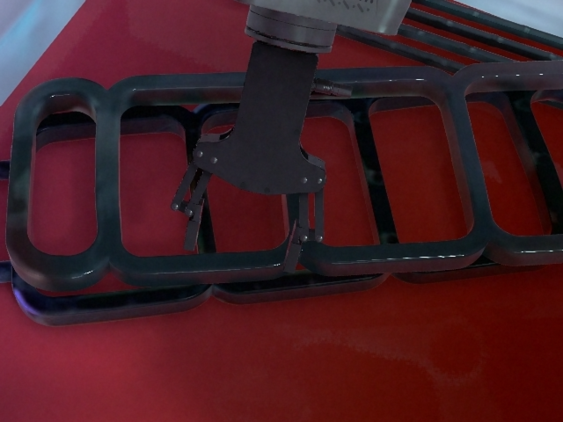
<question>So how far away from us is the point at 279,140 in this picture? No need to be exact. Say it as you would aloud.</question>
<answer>Sixty-four centimetres</answer>
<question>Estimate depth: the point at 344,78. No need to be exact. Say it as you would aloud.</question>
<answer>Eighty-one centimetres</answer>
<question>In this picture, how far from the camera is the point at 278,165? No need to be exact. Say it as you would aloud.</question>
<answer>Sixty-five centimetres</answer>
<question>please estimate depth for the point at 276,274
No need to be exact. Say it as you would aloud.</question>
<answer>Seventy-three centimetres</answer>
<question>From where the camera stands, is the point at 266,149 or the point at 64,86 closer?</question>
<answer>The point at 266,149</answer>
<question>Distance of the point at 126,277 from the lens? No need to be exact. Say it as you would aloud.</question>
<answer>Seventy-one centimetres</answer>
